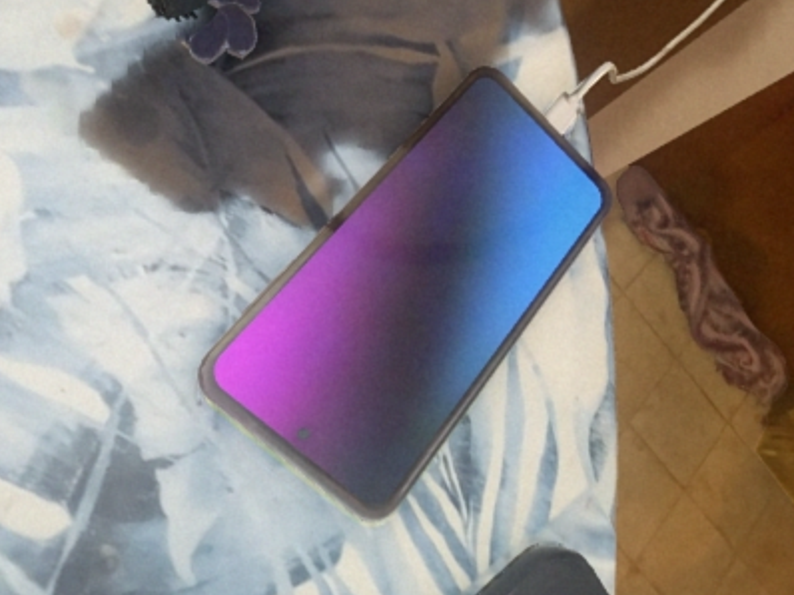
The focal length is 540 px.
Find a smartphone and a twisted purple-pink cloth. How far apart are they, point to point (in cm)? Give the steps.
Smartphone: at (366, 312), depth ≈ 17.8 cm
Twisted purple-pink cloth: at (735, 350), depth ≈ 123.0 cm
Offset across the image ≈ 75.0 cm
Depth offset = 123.0 - 17.8 = 105.2 cm
Total distance = sqrt(offset across the image^2 + depth offset^2) = sqrt(75.0^2 + 105.2^2) = 129.2 cm
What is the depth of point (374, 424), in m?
0.174
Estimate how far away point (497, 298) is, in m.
0.195
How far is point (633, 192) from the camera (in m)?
1.193
